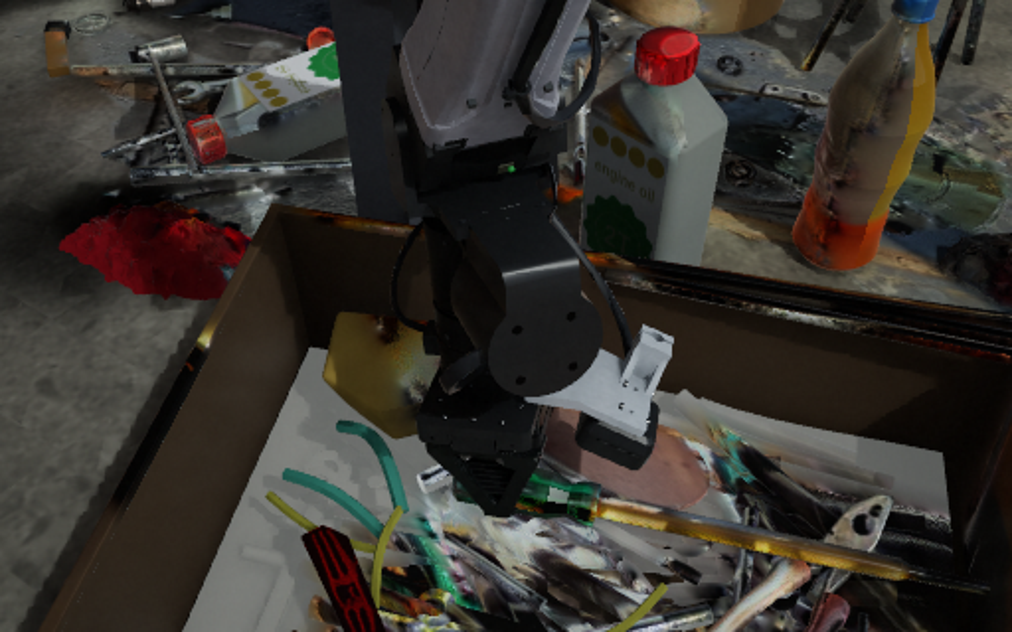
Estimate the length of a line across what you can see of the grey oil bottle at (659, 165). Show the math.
Real span: about 9.5 cm
Endpoints: (587, 154), (717, 174)
Span in pixels = sqrt((717 - 587)^2 + (174 - 154)^2) = 132 px
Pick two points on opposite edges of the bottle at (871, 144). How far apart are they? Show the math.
Real span: about 7.0 cm
Endpoints: (824, 125), (911, 161)
Span in pixels = sqrt((911 - 824)^2 + (161 - 125)^2) = 94 px
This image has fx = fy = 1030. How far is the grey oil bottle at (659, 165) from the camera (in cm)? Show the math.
Distance from the camera = focal length * real span / span in pixels = 1030 * 9.5 / 132 = 74.1 cm
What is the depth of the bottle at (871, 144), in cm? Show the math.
Distance from the camera = focal length * real span / span in pixels = 1030 * 7.0 / 94 = 76.7 cm
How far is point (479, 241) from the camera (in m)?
0.469
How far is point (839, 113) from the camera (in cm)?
75.4
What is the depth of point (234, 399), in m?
0.664
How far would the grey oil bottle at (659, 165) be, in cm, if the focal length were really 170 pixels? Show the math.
Distance from the camera = focal length * real span / span in pixels = 170 * 9.5 / 132 = 12.2 cm
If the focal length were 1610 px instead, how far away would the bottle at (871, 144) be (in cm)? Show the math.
Distance from the camera = focal length * real span / span in pixels = 1610 * 7.0 / 94 = 119.9 cm
